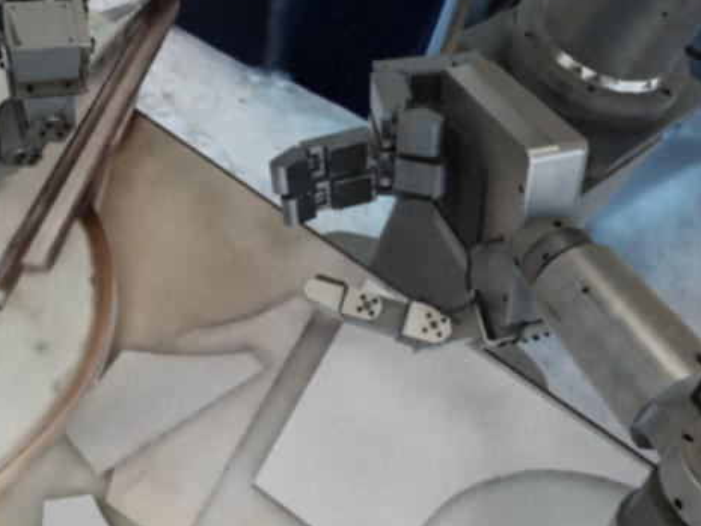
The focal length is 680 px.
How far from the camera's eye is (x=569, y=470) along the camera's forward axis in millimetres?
546

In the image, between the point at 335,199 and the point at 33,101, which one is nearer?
the point at 33,101

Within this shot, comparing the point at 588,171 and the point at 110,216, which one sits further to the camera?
the point at 110,216

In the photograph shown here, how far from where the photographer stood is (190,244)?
59.3 centimetres

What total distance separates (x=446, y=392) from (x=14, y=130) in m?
0.370

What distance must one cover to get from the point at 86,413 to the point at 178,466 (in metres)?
0.077

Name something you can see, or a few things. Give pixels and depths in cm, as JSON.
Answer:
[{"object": "long strip", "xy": [109, 119], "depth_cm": 57.5}, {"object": "curved light grey offcut", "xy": [376, 466], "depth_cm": 51.1}, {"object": "flat grey offcut", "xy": [116, 422], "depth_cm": 48.7}]

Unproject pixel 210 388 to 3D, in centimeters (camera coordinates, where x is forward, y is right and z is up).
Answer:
(51.7, -10.8, -9.6)

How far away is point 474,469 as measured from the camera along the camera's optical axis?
52.7 centimetres

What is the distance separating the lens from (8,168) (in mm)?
429

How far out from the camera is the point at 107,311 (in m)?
0.510

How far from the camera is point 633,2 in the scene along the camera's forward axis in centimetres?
43.4

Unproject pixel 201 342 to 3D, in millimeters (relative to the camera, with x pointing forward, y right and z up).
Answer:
(542, -120, -64)

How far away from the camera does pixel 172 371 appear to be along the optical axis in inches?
20.38

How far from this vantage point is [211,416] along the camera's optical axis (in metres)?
0.512

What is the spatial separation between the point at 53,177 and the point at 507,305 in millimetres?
373

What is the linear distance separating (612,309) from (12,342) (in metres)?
0.386

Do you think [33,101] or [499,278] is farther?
[499,278]
